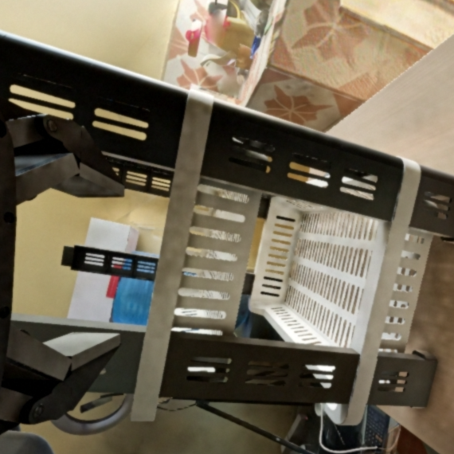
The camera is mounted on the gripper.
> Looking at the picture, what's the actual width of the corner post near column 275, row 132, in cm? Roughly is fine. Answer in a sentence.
In reality, the corner post near column 275, row 132 is 6 cm wide.
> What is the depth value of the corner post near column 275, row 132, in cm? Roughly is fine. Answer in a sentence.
Looking through the camera, the corner post near column 275, row 132 is about 23 cm away.
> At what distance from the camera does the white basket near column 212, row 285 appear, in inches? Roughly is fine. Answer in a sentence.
In this image, the depth of the white basket near column 212, row 285 is roughly 10 in.
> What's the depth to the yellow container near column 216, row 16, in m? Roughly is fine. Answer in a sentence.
The camera is separated from the yellow container near column 216, row 16 by 0.99 m.
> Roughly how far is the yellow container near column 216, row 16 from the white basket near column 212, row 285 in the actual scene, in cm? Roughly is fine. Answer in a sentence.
As the crow flies, the yellow container near column 216, row 16 to the white basket near column 212, row 285 is 115 cm.
